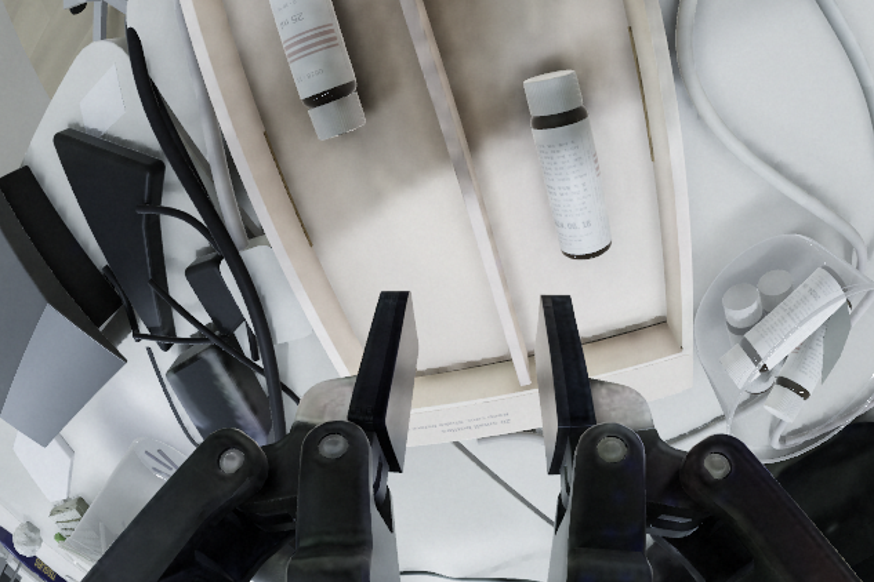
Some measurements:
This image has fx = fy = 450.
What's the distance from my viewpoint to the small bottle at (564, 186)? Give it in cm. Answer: 17.5
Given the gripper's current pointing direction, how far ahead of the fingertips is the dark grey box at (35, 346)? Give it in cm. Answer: 3.2
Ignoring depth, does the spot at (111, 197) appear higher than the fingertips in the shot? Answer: yes
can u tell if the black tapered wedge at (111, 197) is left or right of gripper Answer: left
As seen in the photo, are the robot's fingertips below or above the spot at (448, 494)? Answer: above
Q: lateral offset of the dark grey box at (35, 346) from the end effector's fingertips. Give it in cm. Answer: left 30.2
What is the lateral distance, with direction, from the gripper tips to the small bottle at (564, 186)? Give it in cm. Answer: right 3.3
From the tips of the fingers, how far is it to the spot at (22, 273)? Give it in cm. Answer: 27.3
